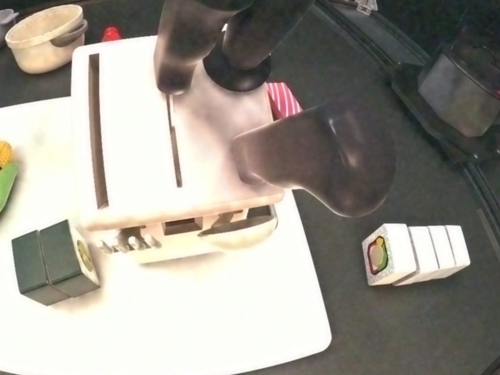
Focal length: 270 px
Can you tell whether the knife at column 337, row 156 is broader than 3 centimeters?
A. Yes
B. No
B
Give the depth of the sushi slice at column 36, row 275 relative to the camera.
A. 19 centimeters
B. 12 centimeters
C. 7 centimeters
B
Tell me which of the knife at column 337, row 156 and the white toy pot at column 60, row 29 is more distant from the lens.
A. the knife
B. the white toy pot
B
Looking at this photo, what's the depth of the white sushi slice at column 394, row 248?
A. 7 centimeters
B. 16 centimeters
B
